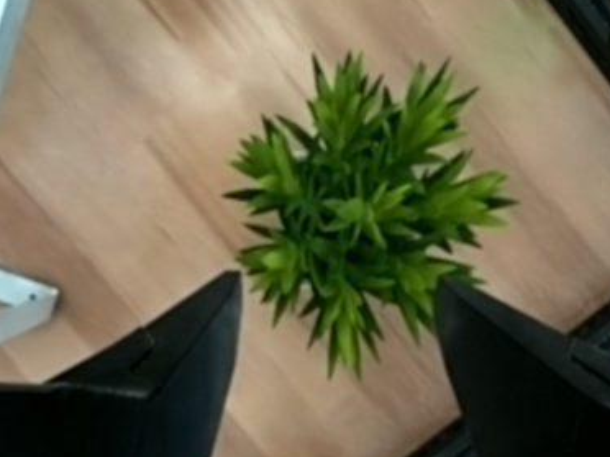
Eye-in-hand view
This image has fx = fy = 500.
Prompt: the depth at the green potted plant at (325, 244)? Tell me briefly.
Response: The z-distance from the camera to the green potted plant at (325, 244) is 9.2 in.

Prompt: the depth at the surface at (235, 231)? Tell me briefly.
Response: The z-distance from the camera to the surface at (235, 231) is 12.3 in.

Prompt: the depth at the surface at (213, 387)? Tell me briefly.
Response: The z-distance from the camera to the surface at (213, 387) is 3.4 in.

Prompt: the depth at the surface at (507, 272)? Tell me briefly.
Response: The z-distance from the camera to the surface at (507, 272) is 12.6 in.

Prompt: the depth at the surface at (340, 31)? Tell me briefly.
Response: The z-distance from the camera to the surface at (340, 31) is 12.2 in.

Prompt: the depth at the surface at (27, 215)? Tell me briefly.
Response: The z-distance from the camera to the surface at (27, 215) is 12.0 in.

